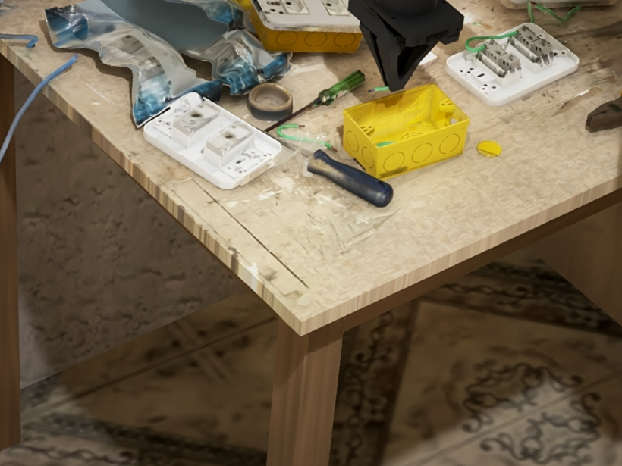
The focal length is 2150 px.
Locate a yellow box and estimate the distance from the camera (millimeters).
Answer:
[412, 107], 2106 millimeters

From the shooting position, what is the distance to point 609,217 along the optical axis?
2.97m

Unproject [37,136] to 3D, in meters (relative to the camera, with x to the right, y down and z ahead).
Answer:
(-0.331, -0.117, 2.598)

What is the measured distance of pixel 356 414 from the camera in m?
2.86

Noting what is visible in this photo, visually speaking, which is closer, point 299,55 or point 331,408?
point 331,408

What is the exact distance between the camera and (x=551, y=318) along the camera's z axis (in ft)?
9.95

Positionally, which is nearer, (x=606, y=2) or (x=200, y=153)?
(x=200, y=153)

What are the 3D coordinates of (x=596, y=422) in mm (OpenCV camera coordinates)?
(383, 254, 2882)

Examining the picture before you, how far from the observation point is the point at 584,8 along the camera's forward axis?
90.79 inches

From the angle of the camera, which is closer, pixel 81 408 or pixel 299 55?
pixel 299 55

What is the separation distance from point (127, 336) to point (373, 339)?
34.1cm

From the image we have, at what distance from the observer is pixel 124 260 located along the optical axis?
2.83 meters

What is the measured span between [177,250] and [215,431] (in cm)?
25.4

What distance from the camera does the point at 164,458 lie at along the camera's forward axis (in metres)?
2.77

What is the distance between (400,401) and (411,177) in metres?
0.87

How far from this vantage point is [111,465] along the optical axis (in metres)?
2.76

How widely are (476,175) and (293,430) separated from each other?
302 mm

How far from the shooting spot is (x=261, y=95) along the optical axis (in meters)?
2.14

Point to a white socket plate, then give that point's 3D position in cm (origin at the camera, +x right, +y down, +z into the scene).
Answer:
[218, 156], at (-8.8, -7.3, 203.9)
